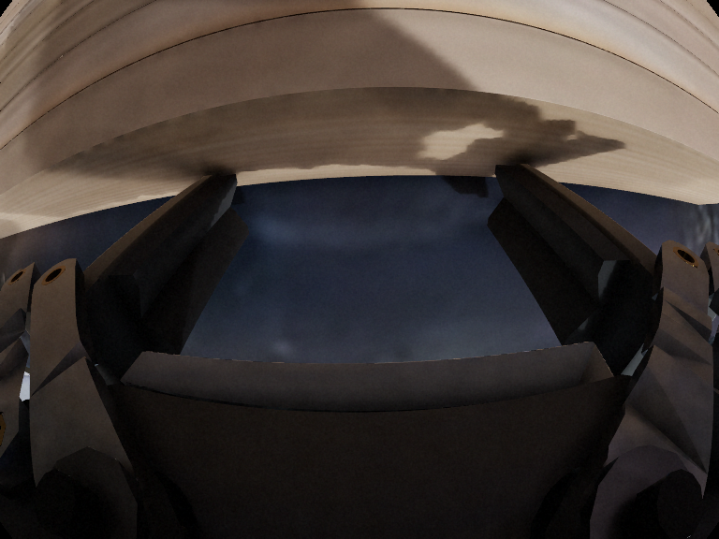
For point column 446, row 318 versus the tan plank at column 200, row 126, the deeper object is point column 446, row 318.
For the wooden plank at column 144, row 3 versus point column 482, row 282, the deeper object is point column 482, row 282.
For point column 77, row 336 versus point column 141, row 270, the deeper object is point column 141, row 270.
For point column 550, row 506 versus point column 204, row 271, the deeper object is point column 204, row 271.
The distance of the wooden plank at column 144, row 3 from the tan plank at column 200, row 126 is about 2 in.
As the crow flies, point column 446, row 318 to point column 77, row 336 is 4 in.
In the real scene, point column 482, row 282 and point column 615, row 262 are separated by 3 in, point to point.
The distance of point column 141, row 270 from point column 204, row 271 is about 1 in.
